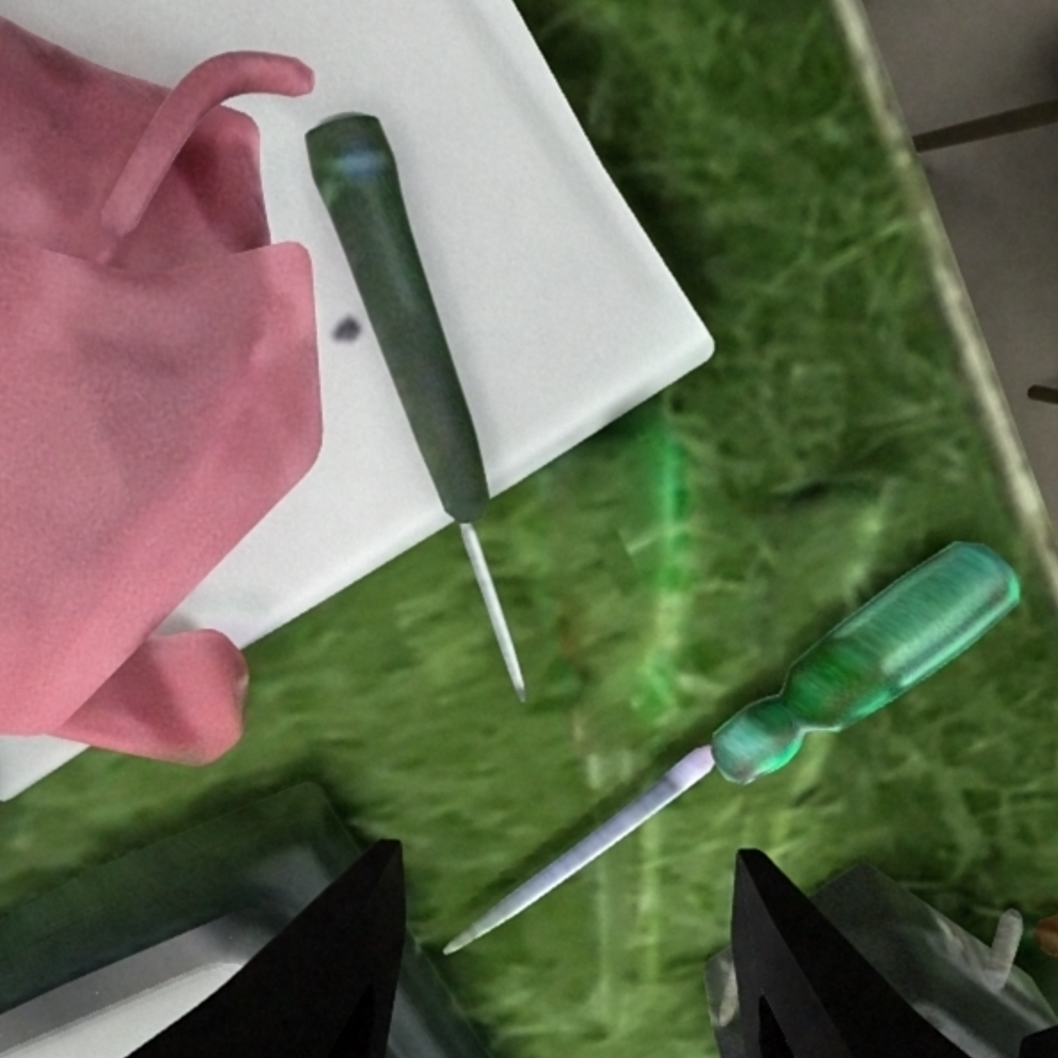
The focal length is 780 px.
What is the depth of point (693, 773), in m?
0.195
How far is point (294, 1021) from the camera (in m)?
0.063
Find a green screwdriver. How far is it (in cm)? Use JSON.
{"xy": [855, 683], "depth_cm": 17.9}
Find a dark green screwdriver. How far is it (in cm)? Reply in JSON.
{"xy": [442, 430], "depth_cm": 16.4}
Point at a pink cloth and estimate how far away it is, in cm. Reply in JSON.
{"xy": [61, 285], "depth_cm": 13.1}
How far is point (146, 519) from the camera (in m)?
0.139
